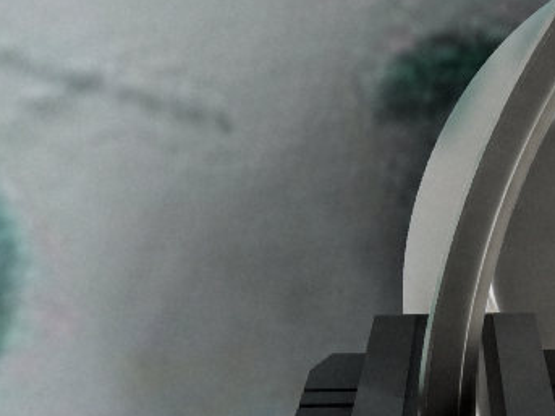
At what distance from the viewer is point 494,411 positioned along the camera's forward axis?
4.88 inches

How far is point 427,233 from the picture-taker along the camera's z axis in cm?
15.9

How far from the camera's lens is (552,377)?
0.14 metres

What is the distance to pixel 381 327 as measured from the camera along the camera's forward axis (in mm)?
149

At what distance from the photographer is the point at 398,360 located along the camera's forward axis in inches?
5.46

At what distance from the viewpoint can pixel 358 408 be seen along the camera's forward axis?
0.418ft

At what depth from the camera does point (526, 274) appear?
7.50 inches
